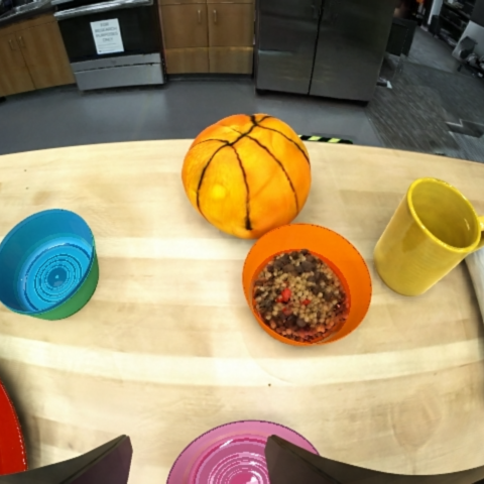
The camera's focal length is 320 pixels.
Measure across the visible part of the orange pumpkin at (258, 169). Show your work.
Physical size ≈ 12.8 cm
Endpoints: (191, 203), (305, 146)
Size in the image = sqrt((305 - 191)^2 + (203 - 146)^2) = 127 px
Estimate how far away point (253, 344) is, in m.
0.283
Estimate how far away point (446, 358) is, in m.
0.247
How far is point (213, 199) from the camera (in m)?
0.293
